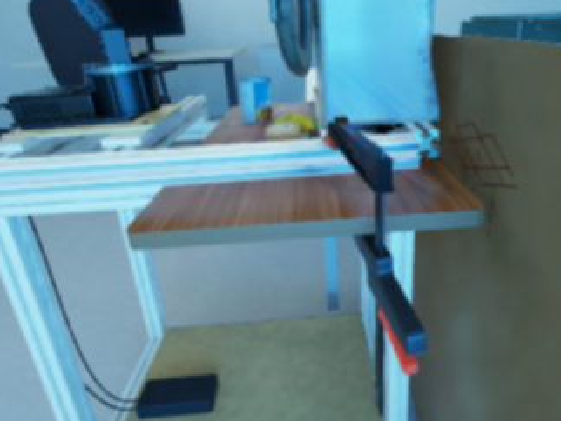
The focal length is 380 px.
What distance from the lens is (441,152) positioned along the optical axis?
59.2cm

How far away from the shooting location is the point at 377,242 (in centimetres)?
36.8

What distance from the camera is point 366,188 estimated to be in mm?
437

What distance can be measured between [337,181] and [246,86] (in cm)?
36.2

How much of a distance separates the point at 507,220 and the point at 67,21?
2.38m

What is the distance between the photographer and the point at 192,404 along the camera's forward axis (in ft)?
3.01

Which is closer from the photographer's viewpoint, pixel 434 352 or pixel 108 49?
pixel 108 49

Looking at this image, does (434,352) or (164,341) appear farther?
(164,341)

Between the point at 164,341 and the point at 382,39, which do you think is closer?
the point at 382,39

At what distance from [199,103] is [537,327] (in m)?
0.72

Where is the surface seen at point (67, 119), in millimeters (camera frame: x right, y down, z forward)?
(-305, -143, 594)

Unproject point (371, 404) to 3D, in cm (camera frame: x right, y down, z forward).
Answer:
(21.2, 41.0, 88.2)

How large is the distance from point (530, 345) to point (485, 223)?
14.3 cm

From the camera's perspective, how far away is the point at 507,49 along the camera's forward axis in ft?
1.15

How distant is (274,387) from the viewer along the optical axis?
3.151ft

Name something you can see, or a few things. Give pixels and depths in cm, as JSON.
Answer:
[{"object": "blue soup can", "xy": [260, 106], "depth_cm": 74.4}, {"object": "washing machine door", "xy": [284, 7], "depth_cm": 52.4}]

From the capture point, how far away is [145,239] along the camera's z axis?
404 millimetres

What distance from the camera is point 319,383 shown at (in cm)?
94.8
